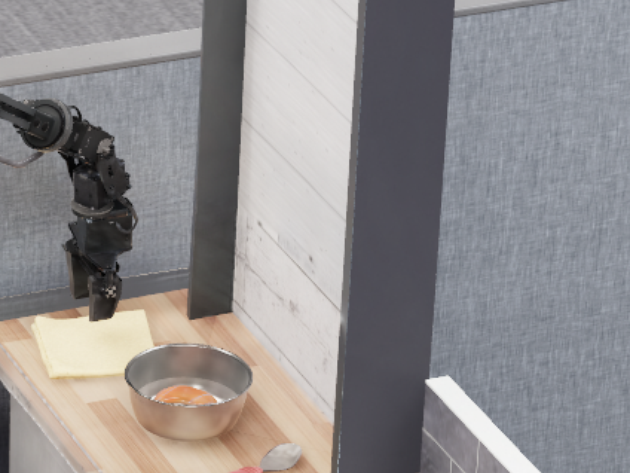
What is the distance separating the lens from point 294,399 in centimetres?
439.4

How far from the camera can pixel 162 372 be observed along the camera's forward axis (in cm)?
438.1

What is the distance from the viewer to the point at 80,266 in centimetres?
442.7

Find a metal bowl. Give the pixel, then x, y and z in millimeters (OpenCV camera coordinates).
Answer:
(216, 366), at (-90, 119, 4379)

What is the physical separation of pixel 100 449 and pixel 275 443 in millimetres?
159

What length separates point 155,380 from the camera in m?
4.379

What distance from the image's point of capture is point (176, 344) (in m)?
4.378

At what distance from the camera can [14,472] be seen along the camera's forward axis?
4.499 meters

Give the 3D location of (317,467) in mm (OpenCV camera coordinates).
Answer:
(2, 206, 4287)

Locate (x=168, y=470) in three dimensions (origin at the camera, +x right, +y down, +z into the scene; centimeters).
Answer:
(-13.0, 20.8, 426.9)

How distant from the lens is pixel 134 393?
4309mm

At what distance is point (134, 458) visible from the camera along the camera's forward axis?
428.4 centimetres
